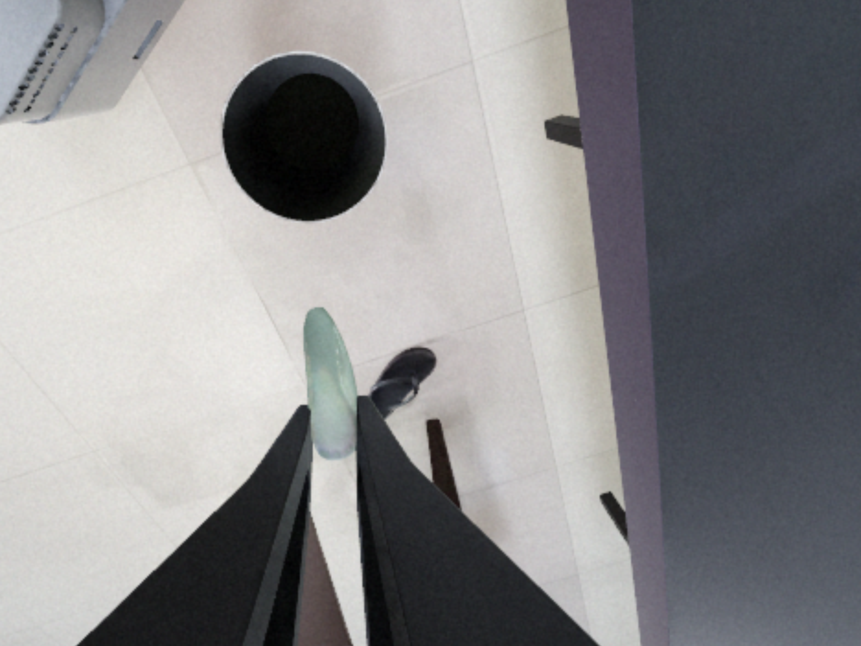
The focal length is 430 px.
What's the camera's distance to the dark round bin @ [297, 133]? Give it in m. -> 0.874 m
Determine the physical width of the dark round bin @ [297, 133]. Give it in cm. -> 24.6 cm
